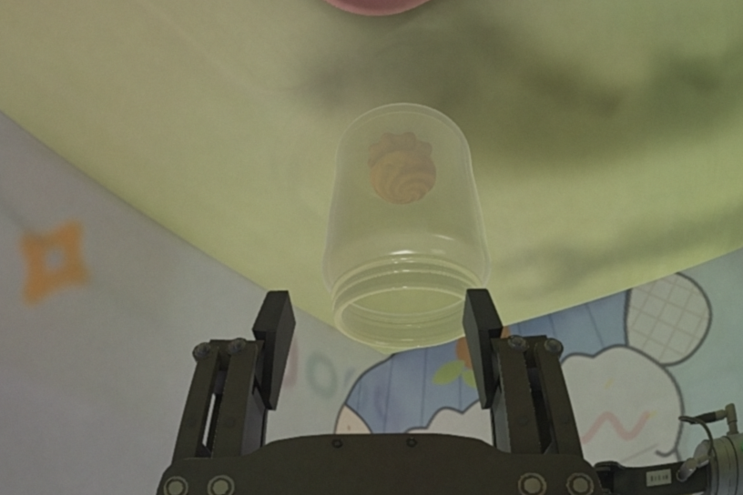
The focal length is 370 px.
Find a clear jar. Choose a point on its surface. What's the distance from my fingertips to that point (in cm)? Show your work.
Where the fingertips would meet: pixel (378, 310), depth ≈ 12.2 cm
Clear jar: pixel (387, 192), depth ≈ 16.2 cm
Ahead = object depth - fingertip depth = 16.2 - 12.2 = 4.0 cm
Right of the fingertips ≈ 0.4 cm
Down from the fingertips ≈ -4.7 cm
Straight-line distance = sqrt(ahead^2 + right^2 + down^2) = sqrt(4.0^2 + 0.4^2 + (-4.7)^2) = 6.2 cm
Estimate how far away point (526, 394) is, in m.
0.080
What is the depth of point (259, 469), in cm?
6.4
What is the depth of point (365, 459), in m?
0.066
